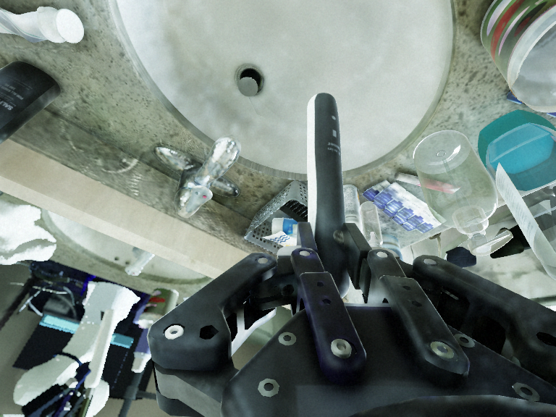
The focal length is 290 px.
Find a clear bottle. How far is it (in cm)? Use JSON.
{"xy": [447, 187], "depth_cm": 33.9}
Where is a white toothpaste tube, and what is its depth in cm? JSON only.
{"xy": [28, 30], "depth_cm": 32.6}
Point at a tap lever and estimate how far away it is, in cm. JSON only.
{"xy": [190, 205], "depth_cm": 38.4}
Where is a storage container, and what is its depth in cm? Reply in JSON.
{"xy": [295, 195], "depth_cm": 45.7}
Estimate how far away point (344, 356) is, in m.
0.069
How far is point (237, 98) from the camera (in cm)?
54.4
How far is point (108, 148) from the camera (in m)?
0.469
